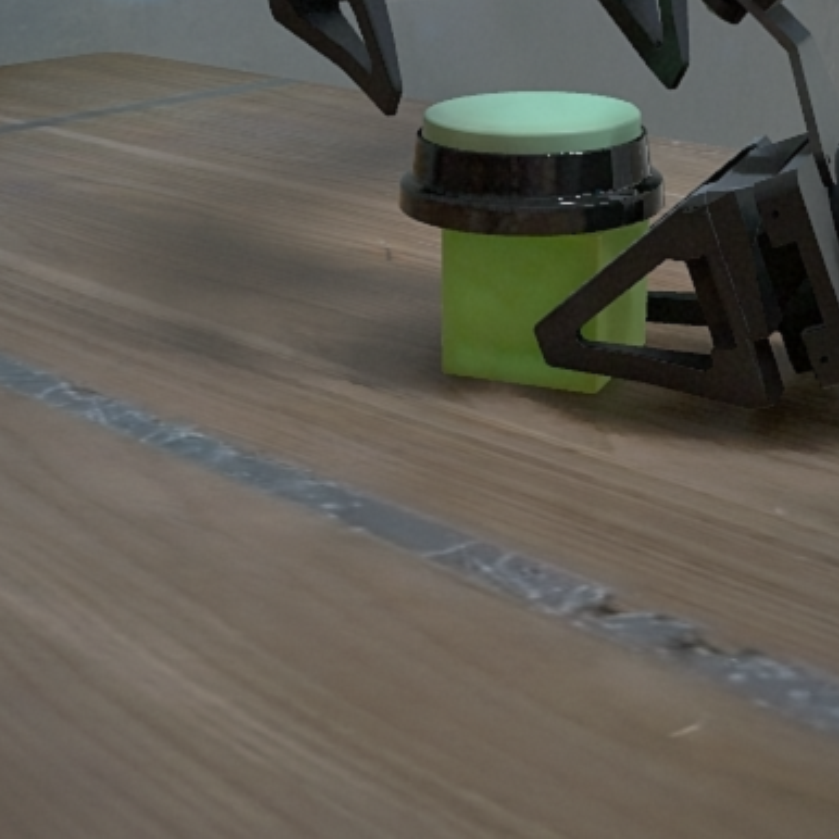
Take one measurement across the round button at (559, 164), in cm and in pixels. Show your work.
True span ~ 7.6 cm
Endpoints: (413, 164), (649, 164)
Apparent span = 649 - 413 = 236 px
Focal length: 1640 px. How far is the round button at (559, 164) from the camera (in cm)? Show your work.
Depth = focal length * true span / apparent span = 1640 * 7.6 / 236 = 52.8 cm
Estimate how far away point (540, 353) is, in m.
0.537
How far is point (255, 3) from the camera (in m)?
1.377
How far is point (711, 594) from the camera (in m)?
0.399
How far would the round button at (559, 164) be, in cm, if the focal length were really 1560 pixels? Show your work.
Depth = focal length * true span / apparent span = 1560 * 7.6 / 236 = 50.2 cm
